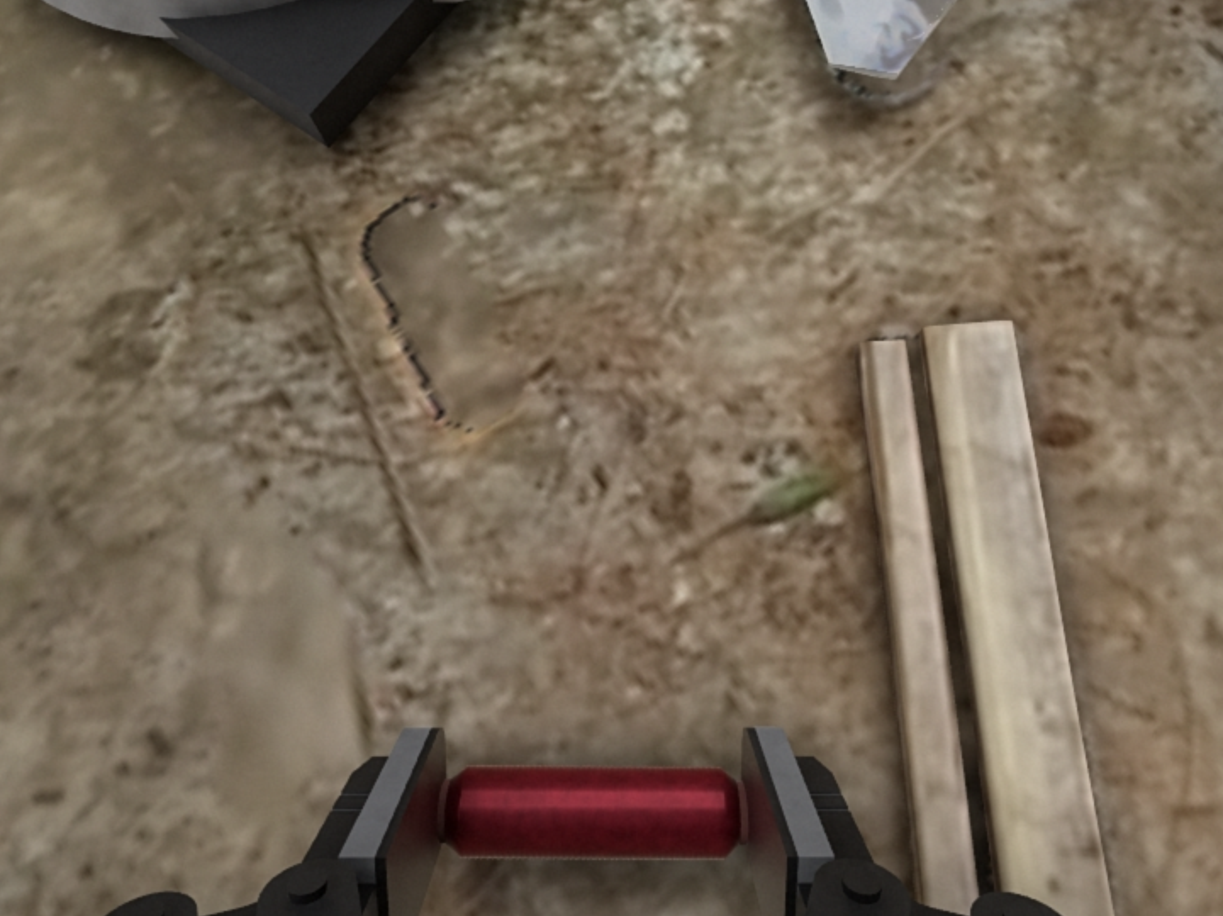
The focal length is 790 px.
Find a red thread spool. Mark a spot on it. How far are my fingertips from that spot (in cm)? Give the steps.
Where the fingertips would meet: pixel (593, 781), depth ~ 14.4 cm
Red thread spool: pixel (635, 816), depth ~ 13.8 cm
Forward = object depth - fingertip depth = 13.8 - 14.4 = -0.6 cm
Right of the fingertips ~ 0.8 cm
Down from the fingertips ~ 0.3 cm
Total distance = sqrt(forward**2 + right**2 + down**2) = sqrt((-0.6)**2 + 0.8**2 + 0.3**2) = 1.0 cm
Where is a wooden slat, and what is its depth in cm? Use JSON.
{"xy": [925, 623], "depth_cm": 16.4}
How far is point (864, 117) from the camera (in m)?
0.202
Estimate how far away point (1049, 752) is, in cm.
15.6
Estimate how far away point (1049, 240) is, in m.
0.193
